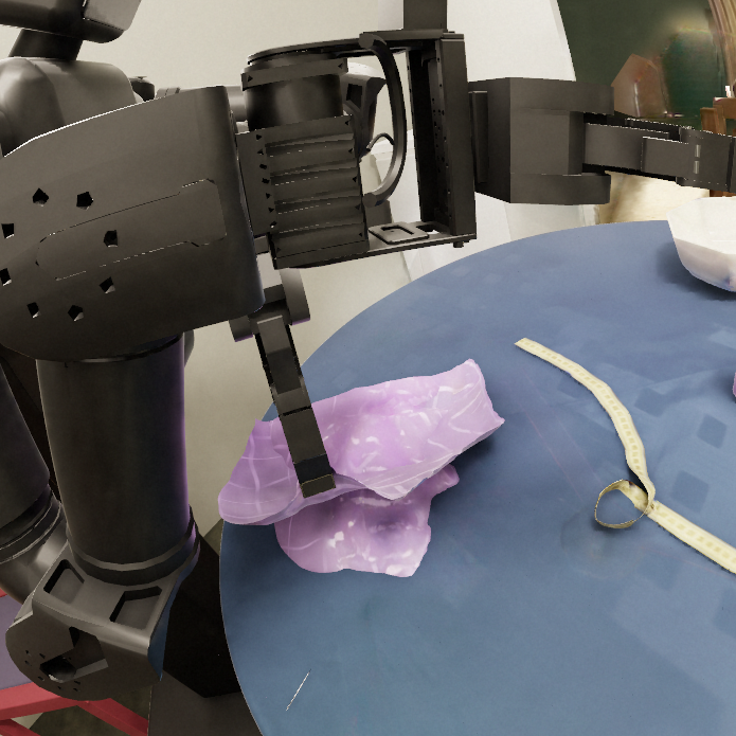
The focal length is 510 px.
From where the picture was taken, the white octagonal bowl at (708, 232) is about 26 in away.
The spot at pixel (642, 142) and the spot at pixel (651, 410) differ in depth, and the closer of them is the spot at pixel (642, 142).
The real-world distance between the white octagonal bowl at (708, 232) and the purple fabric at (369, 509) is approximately 27 in.
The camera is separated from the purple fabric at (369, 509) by 18 in.
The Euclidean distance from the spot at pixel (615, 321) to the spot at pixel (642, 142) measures 19 in.
